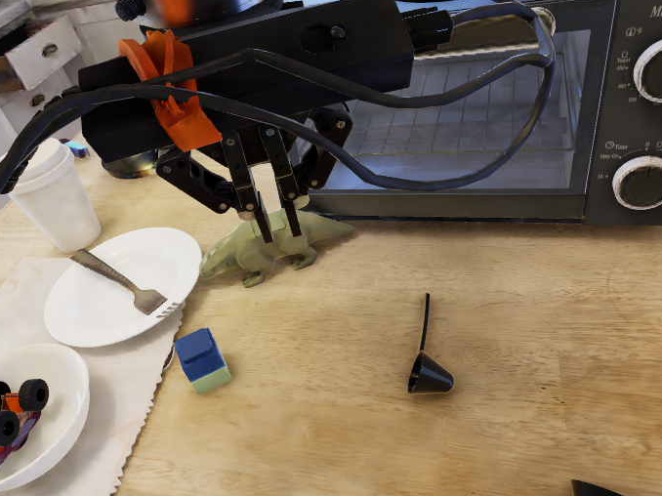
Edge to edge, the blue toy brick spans 3 cm.
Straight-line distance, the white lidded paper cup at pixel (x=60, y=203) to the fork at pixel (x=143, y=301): 18 cm.
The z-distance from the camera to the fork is 52 cm.
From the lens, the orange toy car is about 41 cm away.
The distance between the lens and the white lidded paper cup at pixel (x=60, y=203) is 60 cm.
